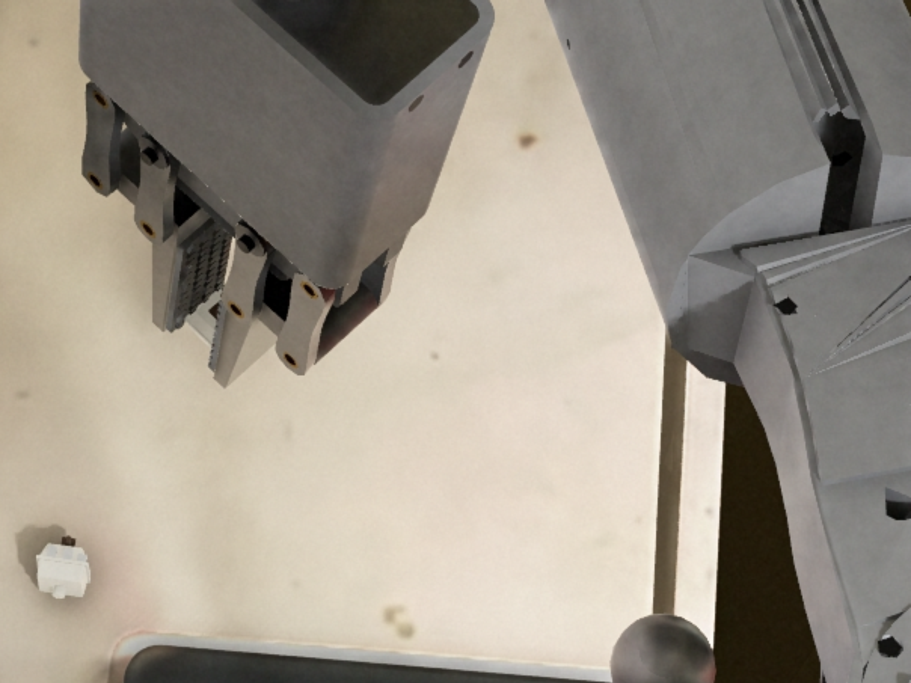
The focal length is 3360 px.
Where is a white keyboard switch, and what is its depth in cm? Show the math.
Position in the image: (71, 570)
Endpoints: (61, 544), (65, 595)
Size in the image = sqrt((65 - 61)^2 + (595 - 544)^2) = 51 px
True size: about 1.5 cm
Depth = focal length * true size / size in the image = 3360 * 1.5 / 51 = 98.8 cm
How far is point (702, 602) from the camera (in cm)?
98.8
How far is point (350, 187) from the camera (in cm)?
78.7
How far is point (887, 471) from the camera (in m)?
0.507
